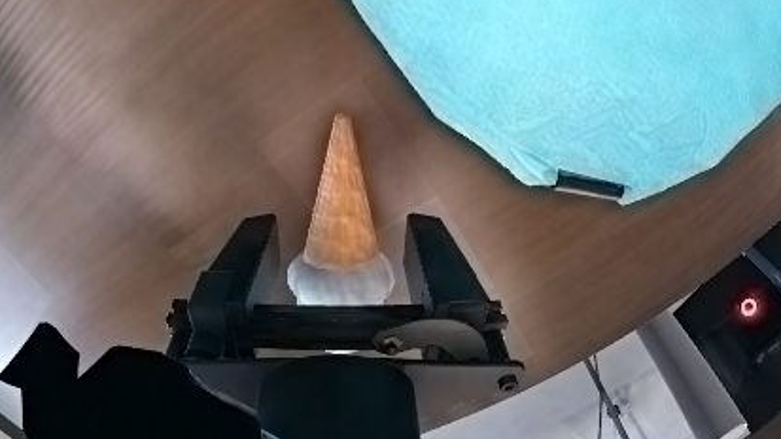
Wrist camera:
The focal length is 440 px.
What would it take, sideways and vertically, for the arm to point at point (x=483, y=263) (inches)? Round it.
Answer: Right: 3 inches; down: 1 inch.
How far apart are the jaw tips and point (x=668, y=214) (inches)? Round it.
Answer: 7 inches.
